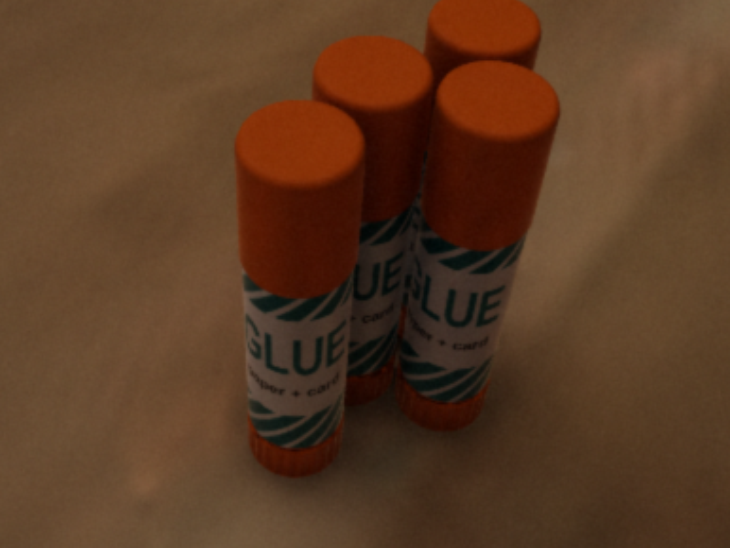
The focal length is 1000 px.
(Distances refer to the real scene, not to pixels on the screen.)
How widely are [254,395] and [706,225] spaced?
5.18 inches

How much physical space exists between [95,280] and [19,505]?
0.057 m

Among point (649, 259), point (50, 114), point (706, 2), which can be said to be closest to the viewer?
point (649, 259)

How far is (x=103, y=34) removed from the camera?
292 mm

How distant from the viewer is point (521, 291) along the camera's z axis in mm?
237

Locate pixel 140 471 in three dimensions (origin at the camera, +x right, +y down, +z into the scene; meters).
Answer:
(-0.045, 0.039, 0.201)

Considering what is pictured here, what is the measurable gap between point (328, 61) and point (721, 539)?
12.1 centimetres

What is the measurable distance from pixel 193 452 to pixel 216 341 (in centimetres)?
2.8

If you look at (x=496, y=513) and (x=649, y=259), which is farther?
(x=649, y=259)

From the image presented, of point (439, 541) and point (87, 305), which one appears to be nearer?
point (439, 541)

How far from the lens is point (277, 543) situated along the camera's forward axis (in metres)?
0.193

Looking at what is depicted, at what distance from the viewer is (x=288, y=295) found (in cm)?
15.7

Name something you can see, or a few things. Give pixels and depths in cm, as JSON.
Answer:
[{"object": "glue stick", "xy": [451, 344], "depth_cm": 18.7}]

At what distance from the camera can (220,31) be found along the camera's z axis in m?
0.296

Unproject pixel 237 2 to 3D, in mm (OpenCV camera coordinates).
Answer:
(-40, -85, 306)

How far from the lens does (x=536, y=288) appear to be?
238 millimetres

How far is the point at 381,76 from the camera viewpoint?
0.155 meters

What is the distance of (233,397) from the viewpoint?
0.699ft
